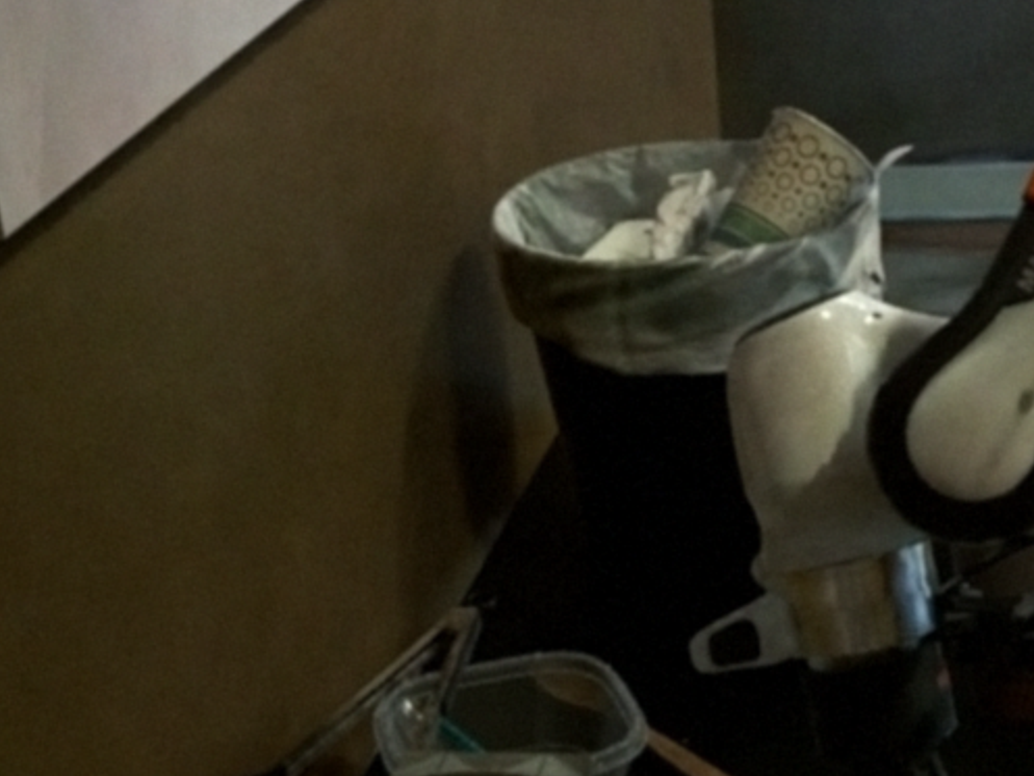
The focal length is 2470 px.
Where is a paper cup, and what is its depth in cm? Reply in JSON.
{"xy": [808, 184], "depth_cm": 168.8}
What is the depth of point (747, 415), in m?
1.264
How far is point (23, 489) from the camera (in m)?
1.183
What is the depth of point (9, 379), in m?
1.166
